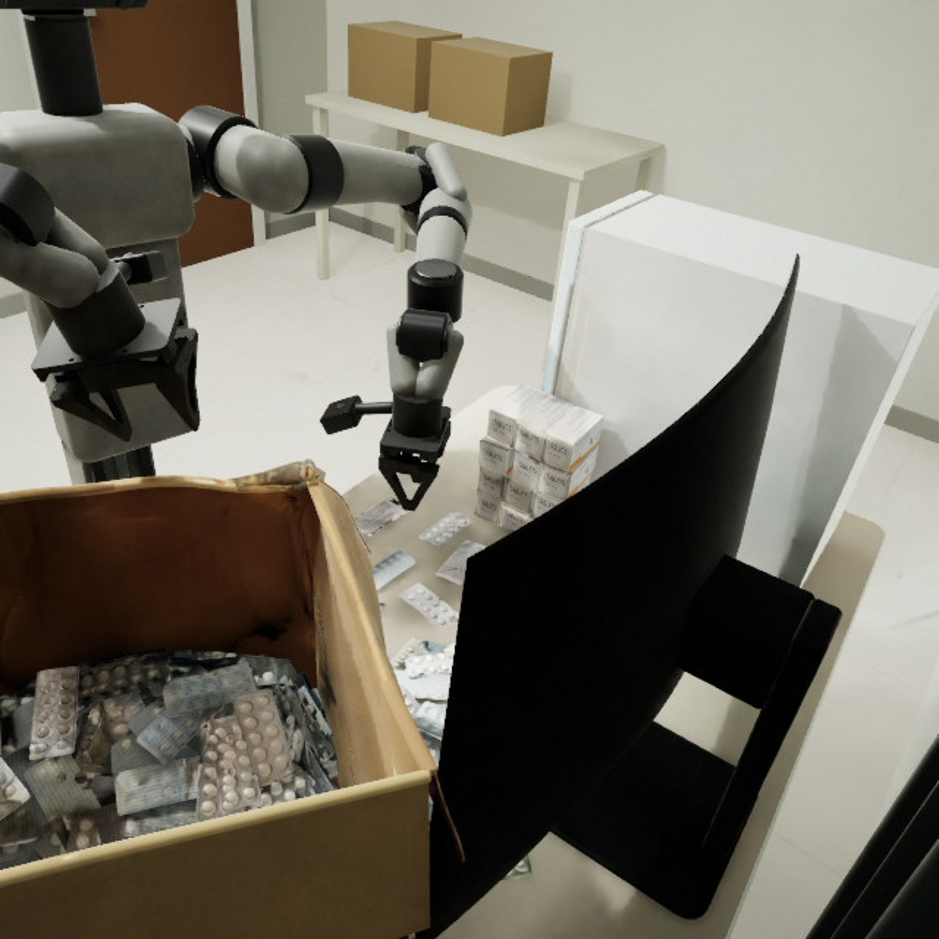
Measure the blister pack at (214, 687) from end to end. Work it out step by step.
Physical size ≈ 7.7 cm
Opposite edges: (164, 700), (254, 677)
Size in the image = √((254 − 164)² + (700 − 677)²) = 93 px
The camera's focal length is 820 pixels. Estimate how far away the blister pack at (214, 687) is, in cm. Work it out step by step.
Distance = focal length × physical size ÷ size in the image = 820 × 7.7 ÷ 93 = 67.9 cm
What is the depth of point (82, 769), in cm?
66.1
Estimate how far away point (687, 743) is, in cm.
85.9
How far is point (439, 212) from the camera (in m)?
1.031
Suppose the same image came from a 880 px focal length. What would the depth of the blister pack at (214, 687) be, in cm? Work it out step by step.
Distance = focal length × physical size ÷ size in the image = 880 × 7.7 ÷ 93 = 72.9 cm
